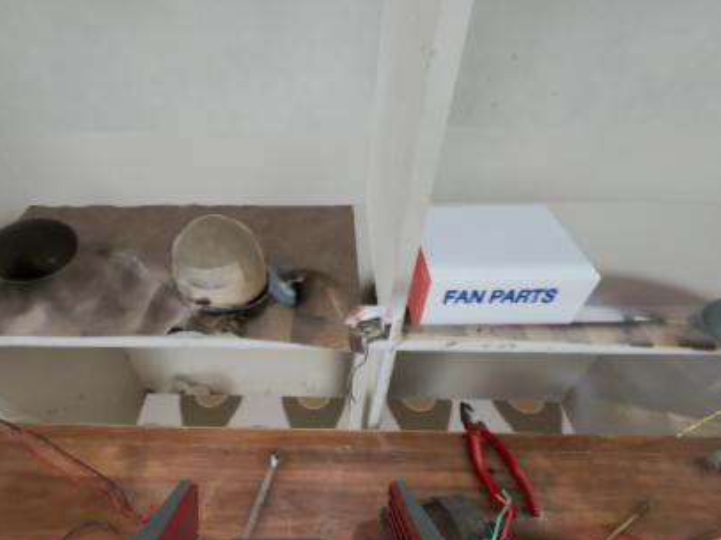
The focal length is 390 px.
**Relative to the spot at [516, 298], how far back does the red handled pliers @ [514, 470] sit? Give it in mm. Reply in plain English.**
Depth difference is 76 millimeters.

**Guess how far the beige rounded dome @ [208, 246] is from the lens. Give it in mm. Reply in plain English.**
Close to 426 millimeters.

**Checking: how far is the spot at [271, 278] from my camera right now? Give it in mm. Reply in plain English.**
Close to 538 millimeters.

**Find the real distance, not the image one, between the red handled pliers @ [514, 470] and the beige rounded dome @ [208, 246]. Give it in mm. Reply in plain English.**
It's about 509 millimeters.

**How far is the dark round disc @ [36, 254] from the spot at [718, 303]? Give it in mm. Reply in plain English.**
About 843 millimeters, straight-line.

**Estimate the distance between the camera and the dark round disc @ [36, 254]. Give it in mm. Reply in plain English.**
It's 471 millimeters away.

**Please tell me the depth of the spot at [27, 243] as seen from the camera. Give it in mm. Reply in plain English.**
472 millimeters, roughly.

